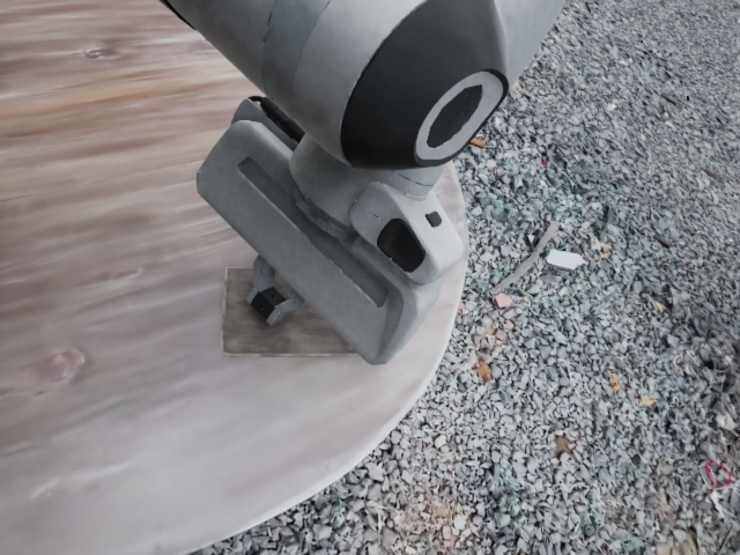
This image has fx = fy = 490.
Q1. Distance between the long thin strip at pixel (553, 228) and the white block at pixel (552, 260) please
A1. 9.6 centimetres

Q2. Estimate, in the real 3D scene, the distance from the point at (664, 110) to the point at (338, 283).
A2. 173.2 centimetres

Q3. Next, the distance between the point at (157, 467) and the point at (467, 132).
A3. 29.4 centimetres

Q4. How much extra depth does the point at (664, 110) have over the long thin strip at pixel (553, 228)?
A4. 41.5 centimetres

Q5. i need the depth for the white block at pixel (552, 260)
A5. 118.0 centimetres

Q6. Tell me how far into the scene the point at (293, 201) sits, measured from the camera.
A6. 34.2 centimetres

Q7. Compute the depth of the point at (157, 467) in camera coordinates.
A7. 33.7 centimetres

